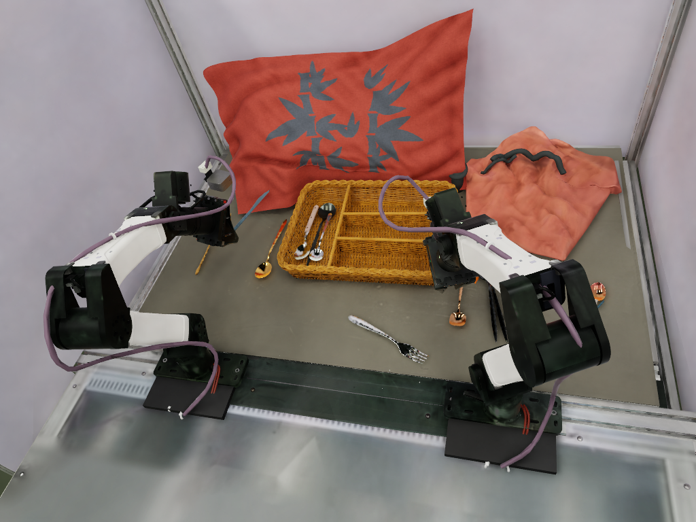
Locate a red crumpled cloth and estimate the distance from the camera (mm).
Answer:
(575, 196), 1194 mm

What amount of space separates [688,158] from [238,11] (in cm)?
109.3

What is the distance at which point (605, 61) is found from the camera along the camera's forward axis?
3.971ft

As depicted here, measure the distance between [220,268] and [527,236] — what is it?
0.73 meters

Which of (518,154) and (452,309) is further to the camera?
(518,154)

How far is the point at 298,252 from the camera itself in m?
1.26

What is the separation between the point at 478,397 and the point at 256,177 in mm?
793

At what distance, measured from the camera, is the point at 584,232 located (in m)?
1.15

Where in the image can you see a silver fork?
[406,346]

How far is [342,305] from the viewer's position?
114.4 cm

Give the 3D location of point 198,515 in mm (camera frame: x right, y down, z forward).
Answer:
(-262, 445, 898)

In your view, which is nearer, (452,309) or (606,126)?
(452,309)

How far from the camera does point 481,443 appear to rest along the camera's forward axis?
88.4cm

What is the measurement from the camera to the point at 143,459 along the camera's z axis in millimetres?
983

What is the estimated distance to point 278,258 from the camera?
118.7 cm

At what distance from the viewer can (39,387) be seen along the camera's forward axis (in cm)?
107.4

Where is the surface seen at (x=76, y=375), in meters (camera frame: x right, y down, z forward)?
(-0.603, 0.254, 1.140)

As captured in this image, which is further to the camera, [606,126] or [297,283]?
[606,126]

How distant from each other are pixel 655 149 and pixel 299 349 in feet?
3.13
